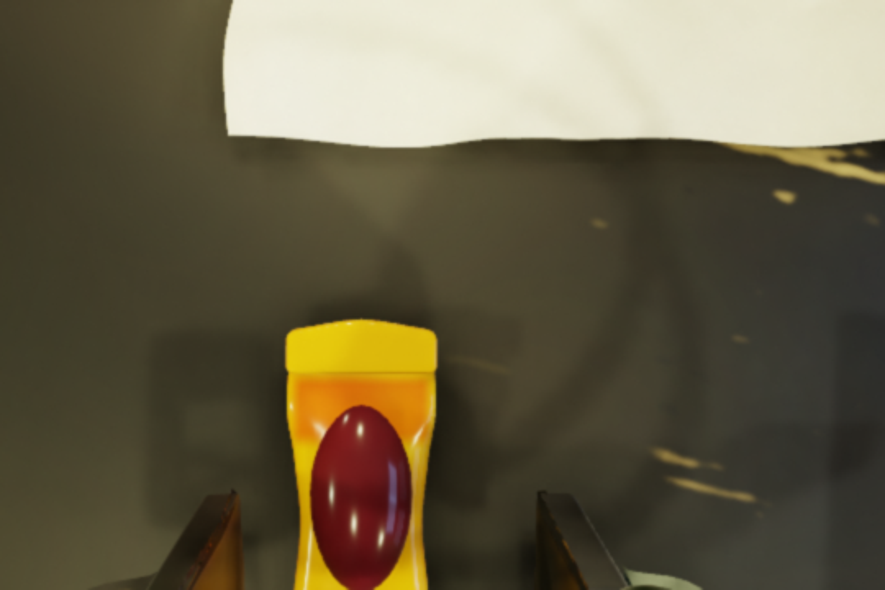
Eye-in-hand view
In the left-right direction, point (x=348, y=412) is displaced from the claw by 7 mm left.
In the pointing direction, the distance still to close between the jaws and point (x=207, y=163) is 32 mm.
Counting only the direction the gripper points, point (x=348, y=412) is ahead of the jaw tips by 5 mm.
Centering the claw on point (x=207, y=163) means moving it 37 mm left and 68 mm up.
